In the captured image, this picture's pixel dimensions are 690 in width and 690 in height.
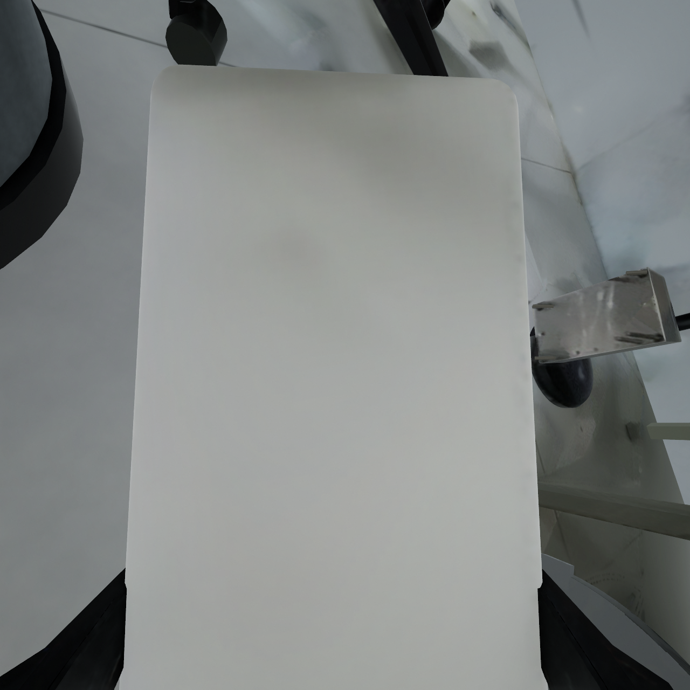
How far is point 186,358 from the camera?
74 millimetres

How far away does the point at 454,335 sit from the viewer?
0.245 ft

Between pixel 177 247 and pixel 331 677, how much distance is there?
0.105 metres

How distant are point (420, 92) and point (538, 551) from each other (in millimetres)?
114

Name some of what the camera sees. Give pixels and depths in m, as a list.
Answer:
- white block (381, 489): 0.072 m

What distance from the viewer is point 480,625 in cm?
7.0

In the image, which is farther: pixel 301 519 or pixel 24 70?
pixel 24 70

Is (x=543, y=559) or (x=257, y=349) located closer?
(x=257, y=349)

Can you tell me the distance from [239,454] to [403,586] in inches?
1.89

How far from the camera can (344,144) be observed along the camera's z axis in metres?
0.078

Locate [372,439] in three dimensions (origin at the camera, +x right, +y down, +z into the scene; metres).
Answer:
(0.006, 0.022, 0.073)

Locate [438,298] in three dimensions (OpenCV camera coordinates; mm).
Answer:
(23, -11, 75)

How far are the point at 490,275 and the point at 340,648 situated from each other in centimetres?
9.2

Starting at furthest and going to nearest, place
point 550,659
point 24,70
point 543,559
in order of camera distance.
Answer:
1. point 543,559
2. point 24,70
3. point 550,659

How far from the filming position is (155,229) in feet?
0.250

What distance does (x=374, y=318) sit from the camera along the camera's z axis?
75 mm

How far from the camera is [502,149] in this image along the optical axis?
0.078 m

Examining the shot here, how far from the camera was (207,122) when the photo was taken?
7.8cm
